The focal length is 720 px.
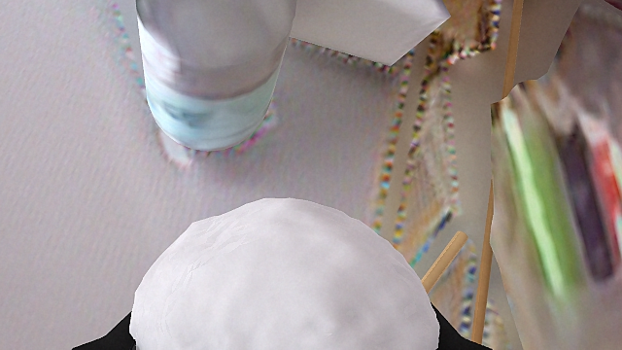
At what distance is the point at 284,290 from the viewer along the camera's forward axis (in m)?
0.136

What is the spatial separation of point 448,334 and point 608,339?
12.3 cm

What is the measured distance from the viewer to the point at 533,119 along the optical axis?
26.7 centimetres

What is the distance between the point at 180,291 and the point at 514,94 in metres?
0.172

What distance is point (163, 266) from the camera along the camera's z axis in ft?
0.506

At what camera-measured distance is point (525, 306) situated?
24.6 cm

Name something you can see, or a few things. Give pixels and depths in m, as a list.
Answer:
- thin wooden stick (449, 253): 0.260 m

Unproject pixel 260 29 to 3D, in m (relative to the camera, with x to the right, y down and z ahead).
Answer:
(-0.014, -0.041, 0.204)

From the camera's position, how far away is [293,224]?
0.148 m

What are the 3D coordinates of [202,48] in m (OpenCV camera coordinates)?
(-0.030, -0.035, 0.199)

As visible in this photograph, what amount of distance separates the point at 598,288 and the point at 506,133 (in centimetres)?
6.3

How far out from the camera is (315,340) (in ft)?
0.436

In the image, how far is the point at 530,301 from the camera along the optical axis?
0.809ft

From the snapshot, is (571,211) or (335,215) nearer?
(335,215)

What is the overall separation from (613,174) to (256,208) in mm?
166

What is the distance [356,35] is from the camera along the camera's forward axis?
0.258m

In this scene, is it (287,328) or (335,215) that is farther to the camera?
(335,215)

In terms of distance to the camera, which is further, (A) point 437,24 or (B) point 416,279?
(A) point 437,24
